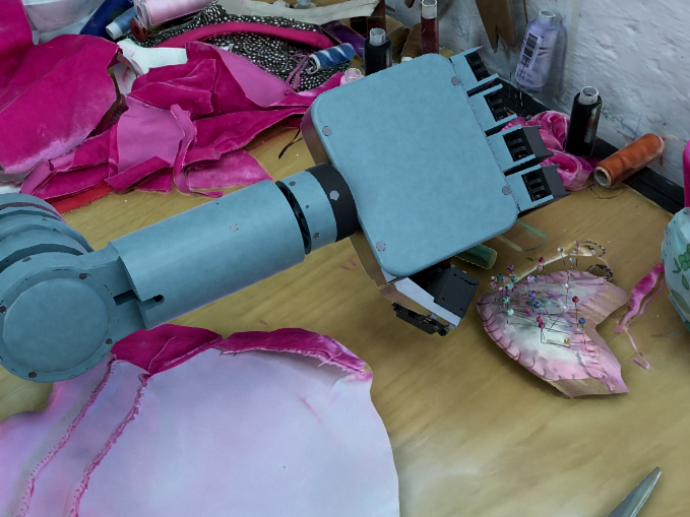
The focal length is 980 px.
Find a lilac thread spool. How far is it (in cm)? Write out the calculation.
Location: (539, 55)
Edge pixels: (527, 93), (548, 11)
Span in pixels = √((548 − 527)² + (93 − 11)²) = 85 px
True span ≈ 6.4 cm
Distance from the camera = focal length × true span / span in pixels = 980 × 6.4 / 85 = 73.8 cm
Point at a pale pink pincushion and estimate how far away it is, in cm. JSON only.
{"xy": [544, 315], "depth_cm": 59.8}
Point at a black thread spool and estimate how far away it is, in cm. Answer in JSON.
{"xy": [582, 119], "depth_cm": 68.0}
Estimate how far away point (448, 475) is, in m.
0.550
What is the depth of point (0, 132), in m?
0.692
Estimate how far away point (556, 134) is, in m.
0.719
